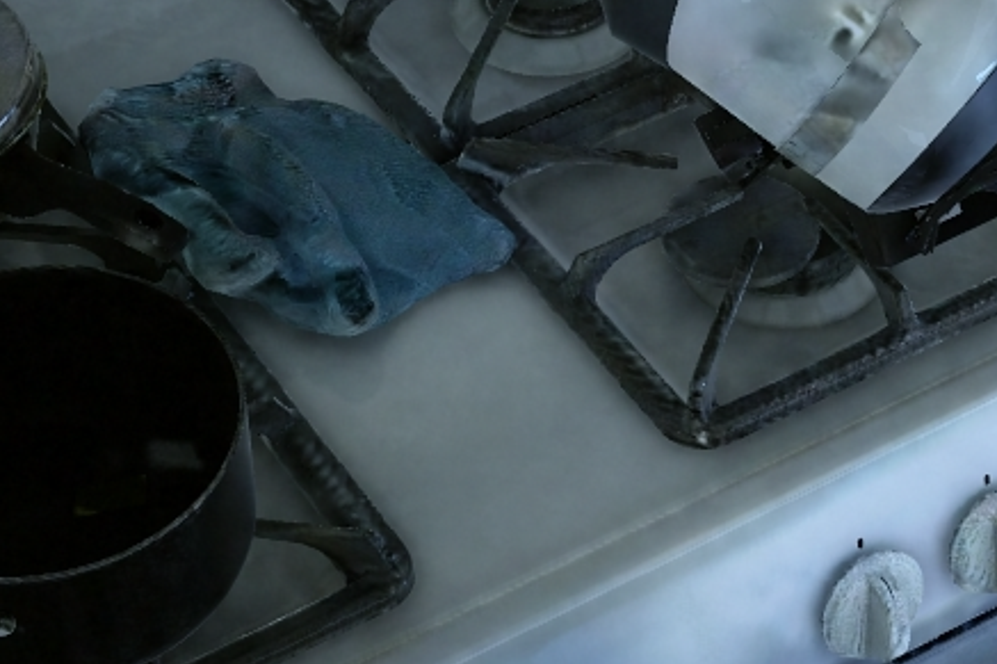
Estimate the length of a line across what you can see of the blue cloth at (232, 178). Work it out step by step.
Actual size ~ 20.2 cm
Edges: (86, 116), (463, 278)
Size in the image = sqrt((463 - 86)**2 + (278 - 116)**2) = 410 px
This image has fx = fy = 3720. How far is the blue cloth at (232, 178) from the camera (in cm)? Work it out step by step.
Depth = focal length * actual size / size in the image = 3720 * 20.2 / 410 = 183.3 cm
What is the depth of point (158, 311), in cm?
166.6
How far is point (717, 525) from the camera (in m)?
1.70
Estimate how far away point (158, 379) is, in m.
1.70
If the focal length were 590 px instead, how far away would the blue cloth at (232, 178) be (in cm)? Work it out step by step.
Depth = focal length * actual size / size in the image = 590 * 20.2 / 410 = 29.1 cm
